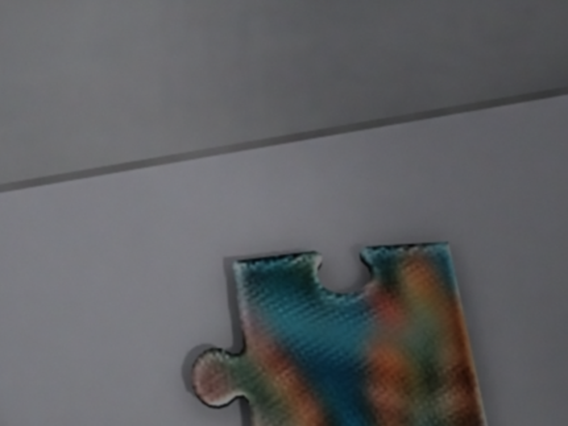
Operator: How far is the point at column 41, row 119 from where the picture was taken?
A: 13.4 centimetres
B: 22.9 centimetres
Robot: B: 22.9 centimetres
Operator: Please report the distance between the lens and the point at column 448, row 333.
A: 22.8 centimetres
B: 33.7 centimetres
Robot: A: 22.8 centimetres
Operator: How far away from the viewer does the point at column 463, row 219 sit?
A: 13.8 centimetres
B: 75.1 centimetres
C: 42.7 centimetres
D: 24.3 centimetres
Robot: D: 24.3 centimetres
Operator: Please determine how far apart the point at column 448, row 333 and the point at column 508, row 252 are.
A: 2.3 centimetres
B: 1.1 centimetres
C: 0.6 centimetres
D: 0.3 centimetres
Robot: A: 2.3 centimetres
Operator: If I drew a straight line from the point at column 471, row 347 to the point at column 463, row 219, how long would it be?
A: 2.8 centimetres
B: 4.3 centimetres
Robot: A: 2.8 centimetres
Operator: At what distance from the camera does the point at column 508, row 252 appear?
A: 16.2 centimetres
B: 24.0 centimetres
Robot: B: 24.0 centimetres
